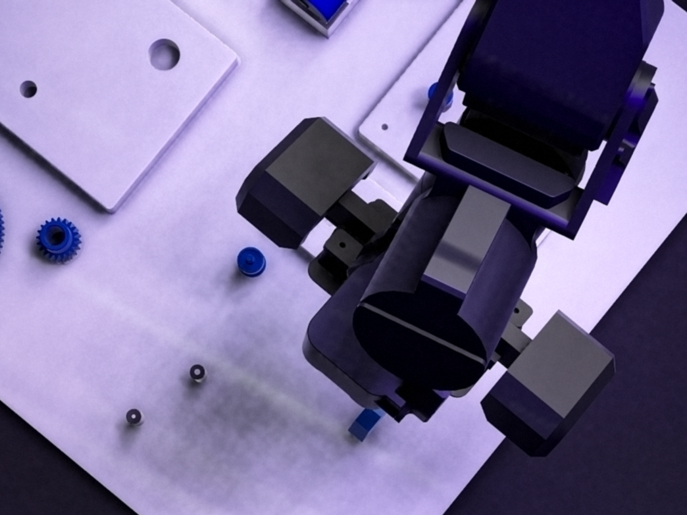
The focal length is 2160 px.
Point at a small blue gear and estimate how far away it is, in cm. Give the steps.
Pixel: (68, 249)
Opposite edges: (43, 253), (74, 226)
Size in the image = √((74 - 43)² + (253 - 226)²) = 41 px
True size ≈ 2.2 cm
Distance = focal length · true size / size in the image = 2160 · 2.2 / 41 = 115.9 cm
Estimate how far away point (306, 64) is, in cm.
113.5
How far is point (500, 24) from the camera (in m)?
0.830
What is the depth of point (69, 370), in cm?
112.4
